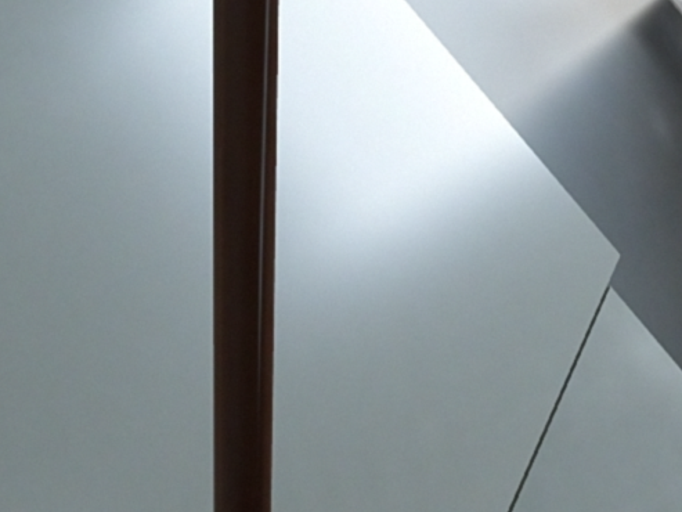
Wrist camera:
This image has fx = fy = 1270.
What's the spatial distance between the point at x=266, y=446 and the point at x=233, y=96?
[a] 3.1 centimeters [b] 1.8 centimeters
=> a
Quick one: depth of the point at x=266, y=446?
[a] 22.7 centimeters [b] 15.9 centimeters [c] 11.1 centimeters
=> c
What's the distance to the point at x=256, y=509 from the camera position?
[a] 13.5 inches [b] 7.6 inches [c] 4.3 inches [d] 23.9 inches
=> c
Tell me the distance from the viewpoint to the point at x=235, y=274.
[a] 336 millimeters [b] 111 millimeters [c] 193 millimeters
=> b
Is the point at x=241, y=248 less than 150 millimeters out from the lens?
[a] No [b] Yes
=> b
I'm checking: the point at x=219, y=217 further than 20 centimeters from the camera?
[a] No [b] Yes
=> a
